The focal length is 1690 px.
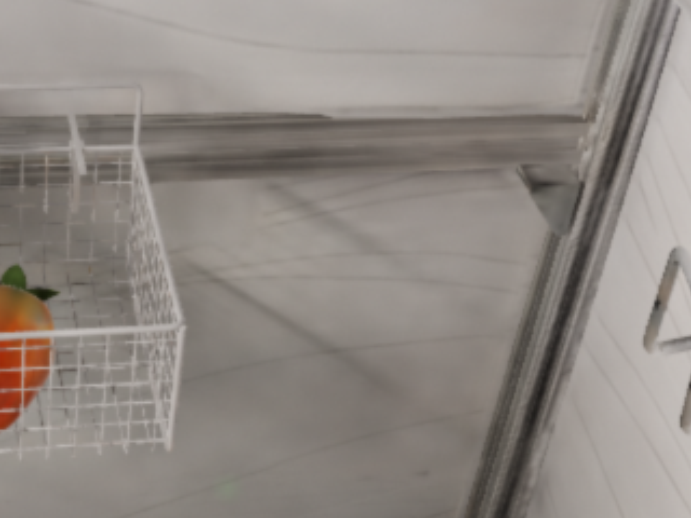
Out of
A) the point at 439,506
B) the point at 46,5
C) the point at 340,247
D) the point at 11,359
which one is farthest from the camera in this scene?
the point at 439,506

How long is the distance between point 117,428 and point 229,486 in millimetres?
98

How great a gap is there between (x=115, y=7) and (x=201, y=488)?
1.228 ft

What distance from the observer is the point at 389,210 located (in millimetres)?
991

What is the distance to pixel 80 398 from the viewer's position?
1033 mm

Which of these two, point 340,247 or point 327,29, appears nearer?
point 327,29

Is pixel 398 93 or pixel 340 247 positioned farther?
pixel 340 247

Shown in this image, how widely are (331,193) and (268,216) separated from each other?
39 mm

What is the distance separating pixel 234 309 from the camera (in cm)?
101.6

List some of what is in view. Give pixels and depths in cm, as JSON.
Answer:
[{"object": "white wire basket", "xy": [74, 188], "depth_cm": 87.4}]

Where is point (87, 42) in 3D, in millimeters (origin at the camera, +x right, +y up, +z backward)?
(-134, 113, -871)

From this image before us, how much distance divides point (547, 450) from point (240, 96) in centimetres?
34.8

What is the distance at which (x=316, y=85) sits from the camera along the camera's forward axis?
922 millimetres

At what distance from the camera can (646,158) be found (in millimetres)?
953

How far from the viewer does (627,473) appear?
3.256 ft

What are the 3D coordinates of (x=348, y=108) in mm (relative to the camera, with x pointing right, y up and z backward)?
(2, 83, -937)

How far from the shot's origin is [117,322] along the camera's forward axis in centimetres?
100.1

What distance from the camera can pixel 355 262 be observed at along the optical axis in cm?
101.2
